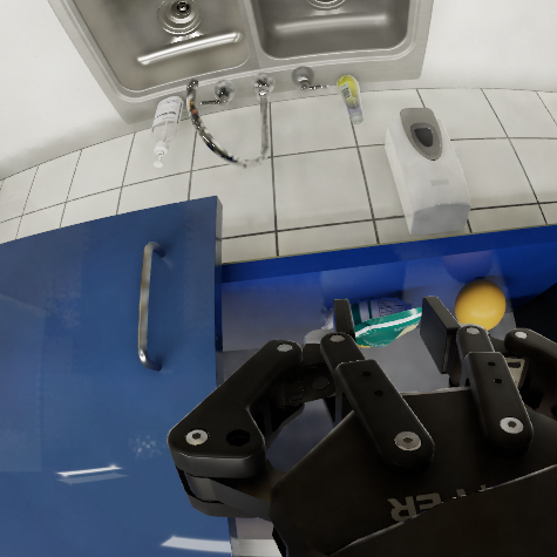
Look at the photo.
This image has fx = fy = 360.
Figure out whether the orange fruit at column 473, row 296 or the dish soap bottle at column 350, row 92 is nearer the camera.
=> The orange fruit is closest.
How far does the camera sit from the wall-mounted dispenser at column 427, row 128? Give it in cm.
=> I'd estimate 63.2 centimetres.
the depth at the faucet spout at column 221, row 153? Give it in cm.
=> About 59.4 centimetres.
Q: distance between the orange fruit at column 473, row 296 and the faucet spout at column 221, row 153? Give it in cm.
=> 46.8 centimetres
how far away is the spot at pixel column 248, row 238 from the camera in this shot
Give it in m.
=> 0.733 metres from the camera.
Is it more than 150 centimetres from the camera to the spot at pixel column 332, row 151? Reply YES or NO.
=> NO
